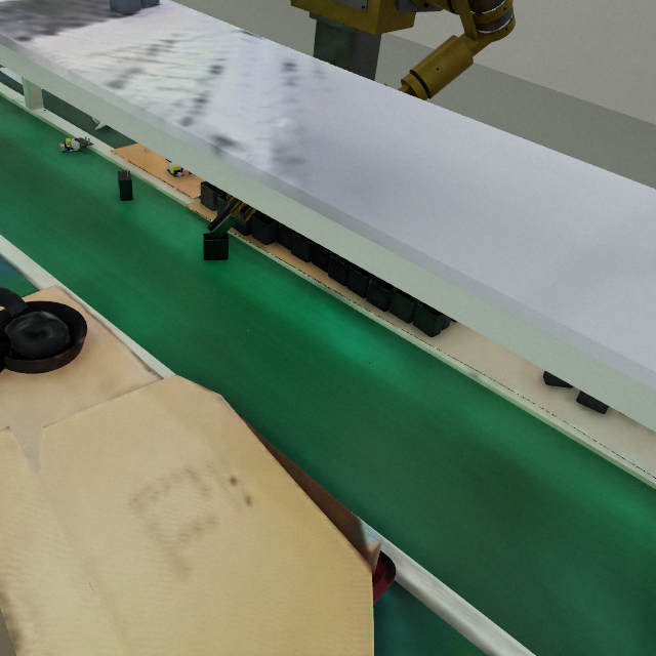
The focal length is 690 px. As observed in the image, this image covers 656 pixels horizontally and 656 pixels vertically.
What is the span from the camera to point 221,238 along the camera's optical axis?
149.0cm

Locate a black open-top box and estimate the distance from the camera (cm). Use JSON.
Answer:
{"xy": [214, 253], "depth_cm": 147.6}

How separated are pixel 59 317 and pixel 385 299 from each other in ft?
2.00

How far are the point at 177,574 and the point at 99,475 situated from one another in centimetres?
18.1

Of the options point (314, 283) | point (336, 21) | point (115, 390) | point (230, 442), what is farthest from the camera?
point (336, 21)

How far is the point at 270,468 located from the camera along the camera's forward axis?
0.92 metres

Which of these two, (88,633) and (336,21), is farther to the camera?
(336,21)

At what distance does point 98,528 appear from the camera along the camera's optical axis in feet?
2.61

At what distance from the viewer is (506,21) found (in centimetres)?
155.3

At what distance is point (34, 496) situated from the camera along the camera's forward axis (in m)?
0.81

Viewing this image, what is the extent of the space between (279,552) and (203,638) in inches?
5.44

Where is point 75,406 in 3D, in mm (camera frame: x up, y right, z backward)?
(-124, -400, -1088)

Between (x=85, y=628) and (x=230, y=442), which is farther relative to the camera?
(x=230, y=442)

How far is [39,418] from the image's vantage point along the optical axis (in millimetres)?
1060

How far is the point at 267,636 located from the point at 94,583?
19.3cm

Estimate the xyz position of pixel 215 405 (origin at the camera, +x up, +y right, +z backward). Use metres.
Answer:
(-0.113, -0.164, -1.004)

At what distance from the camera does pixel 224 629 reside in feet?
2.33

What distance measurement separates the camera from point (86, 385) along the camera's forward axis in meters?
1.13
